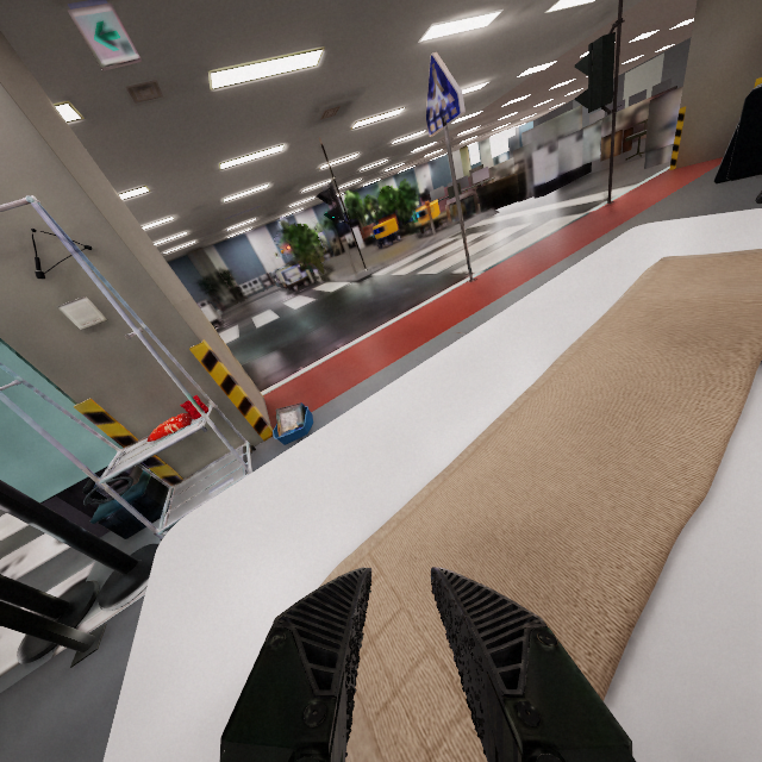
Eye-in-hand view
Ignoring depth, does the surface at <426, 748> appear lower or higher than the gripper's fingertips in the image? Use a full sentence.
The surface at <426, 748> is lower in the image.
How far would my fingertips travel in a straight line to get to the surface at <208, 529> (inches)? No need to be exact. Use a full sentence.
Right now, the surface at <208, 529> is 13 in from the gripper tips.
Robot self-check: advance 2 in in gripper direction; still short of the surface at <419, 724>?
No.
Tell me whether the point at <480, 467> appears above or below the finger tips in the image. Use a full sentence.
The point at <480, 467> appears above the finger tips in the image.
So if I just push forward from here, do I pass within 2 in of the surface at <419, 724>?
No.
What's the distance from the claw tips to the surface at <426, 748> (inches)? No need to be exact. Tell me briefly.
Distance from the fingertips to the surface at <426, 748>: 4 in.
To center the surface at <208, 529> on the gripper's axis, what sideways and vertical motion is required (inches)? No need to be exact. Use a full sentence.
The alignment correction needed for the surface at <208, 529> in gripper coordinates is 9 in to the left and 3 in down.
